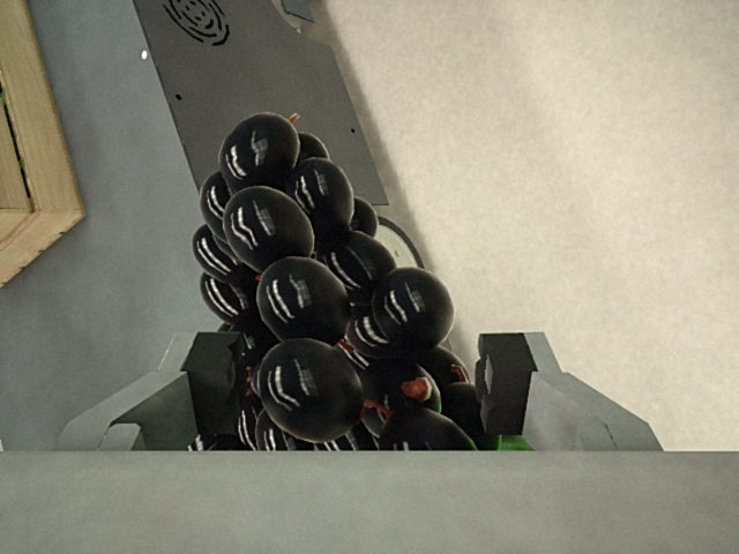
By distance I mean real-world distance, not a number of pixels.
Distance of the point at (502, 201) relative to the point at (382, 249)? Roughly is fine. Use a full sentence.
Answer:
The point at (382, 249) and the point at (502, 201) are 0.88 meters apart.
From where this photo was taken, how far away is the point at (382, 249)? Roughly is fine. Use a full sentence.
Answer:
The point at (382, 249) sits 0.18 meters from the camera.
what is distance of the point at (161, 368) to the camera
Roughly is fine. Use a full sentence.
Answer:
In camera coordinates, the point at (161, 368) has a depth of 0.13 meters.
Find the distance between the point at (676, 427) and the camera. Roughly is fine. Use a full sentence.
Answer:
Looking through the camera, the point at (676, 427) is about 0.89 meters away.
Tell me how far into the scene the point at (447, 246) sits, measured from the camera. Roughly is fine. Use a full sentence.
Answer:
In camera coordinates, the point at (447, 246) has a depth of 1.09 meters.
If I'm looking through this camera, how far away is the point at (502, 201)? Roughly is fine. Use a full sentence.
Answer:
Along the camera's viewing axis, the point at (502, 201) is 1.02 meters out.
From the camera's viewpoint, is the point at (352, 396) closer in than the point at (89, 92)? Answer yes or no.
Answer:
Yes.
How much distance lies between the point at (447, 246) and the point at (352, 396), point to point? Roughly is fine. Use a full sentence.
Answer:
The distance from the point at (447, 246) to the point at (352, 396) is 0.97 meters.
